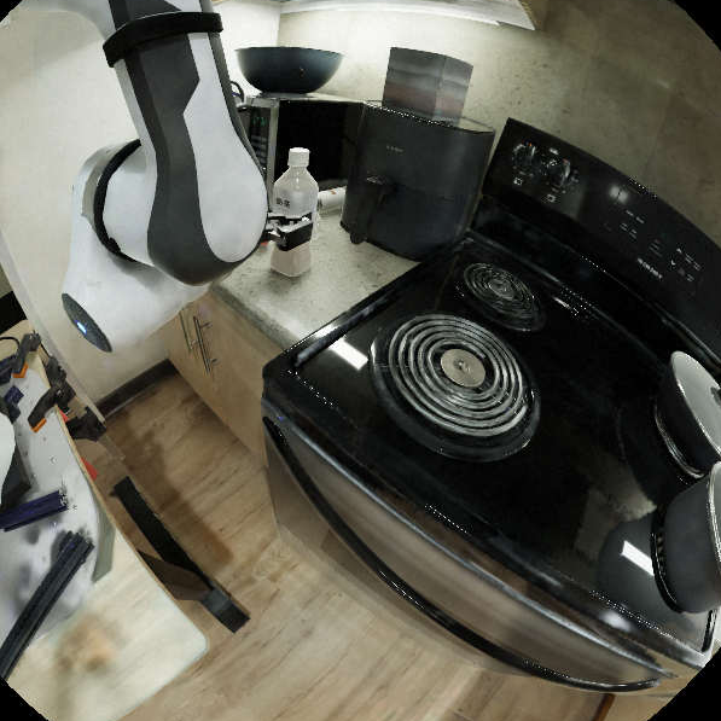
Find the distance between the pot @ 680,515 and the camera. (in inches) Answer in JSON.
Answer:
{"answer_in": 9.2}
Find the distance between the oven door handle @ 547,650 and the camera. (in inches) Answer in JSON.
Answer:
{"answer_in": 11.4}
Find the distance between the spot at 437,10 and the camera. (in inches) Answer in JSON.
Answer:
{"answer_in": 17.9}
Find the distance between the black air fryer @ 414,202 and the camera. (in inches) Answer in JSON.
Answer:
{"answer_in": 22.0}
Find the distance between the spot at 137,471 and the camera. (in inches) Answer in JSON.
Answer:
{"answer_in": 40.5}
